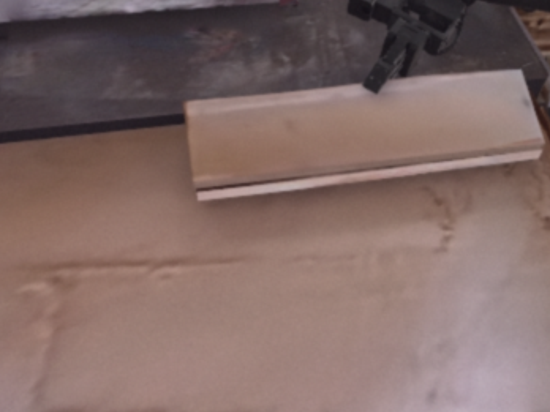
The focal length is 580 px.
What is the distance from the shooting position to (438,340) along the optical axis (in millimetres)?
735

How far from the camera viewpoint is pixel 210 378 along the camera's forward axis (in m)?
0.71

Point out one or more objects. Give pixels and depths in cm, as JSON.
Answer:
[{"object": "wooden plank", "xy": [481, 103], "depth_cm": 88.5}]

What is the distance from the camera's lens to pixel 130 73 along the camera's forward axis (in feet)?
3.38

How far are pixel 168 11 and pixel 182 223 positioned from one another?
1.614ft

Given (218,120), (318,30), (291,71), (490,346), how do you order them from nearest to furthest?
(490,346), (218,120), (291,71), (318,30)

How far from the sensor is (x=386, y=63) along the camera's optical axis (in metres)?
0.88

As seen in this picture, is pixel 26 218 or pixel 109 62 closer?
pixel 26 218

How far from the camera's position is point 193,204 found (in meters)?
0.87

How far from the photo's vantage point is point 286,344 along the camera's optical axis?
0.74m

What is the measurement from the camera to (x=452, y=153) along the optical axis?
85.1cm

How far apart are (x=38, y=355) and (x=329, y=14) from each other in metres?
0.80

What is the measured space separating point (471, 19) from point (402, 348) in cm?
71.3

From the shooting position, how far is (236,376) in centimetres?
71.4

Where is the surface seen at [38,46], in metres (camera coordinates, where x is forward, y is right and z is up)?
(1.069, -0.425, 0.287)

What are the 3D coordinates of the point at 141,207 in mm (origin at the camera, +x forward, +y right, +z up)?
(870, -198, -3)

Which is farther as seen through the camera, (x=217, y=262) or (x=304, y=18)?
(x=304, y=18)

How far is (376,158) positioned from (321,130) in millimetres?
91
